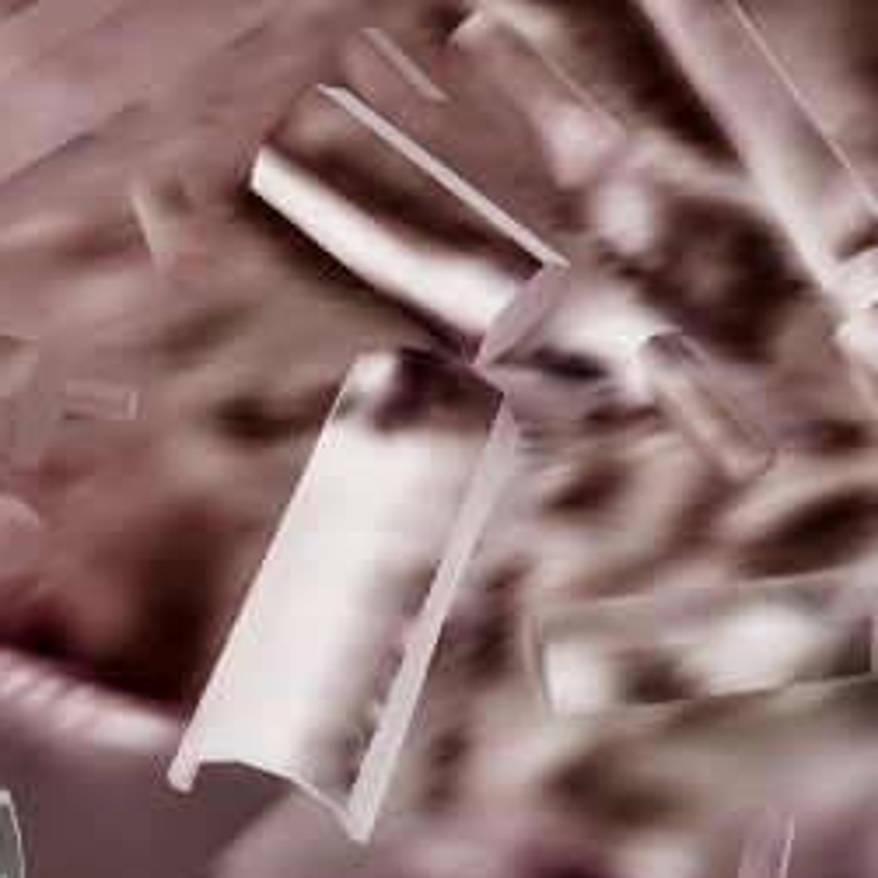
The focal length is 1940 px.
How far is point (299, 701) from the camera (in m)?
0.21
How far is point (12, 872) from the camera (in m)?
0.22
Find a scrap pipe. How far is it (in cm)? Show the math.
Pixel: (316, 610)
Opposite edges: (266, 555), (444, 621)
Span in the image = sqrt((444 - 266)^2 + (621 - 555)^2) = 190 px
True span: about 2.2 cm
Depth = focal length * true span / span in the image = 1940 * 2.2 / 190 = 22.5 cm
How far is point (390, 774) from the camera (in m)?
0.22
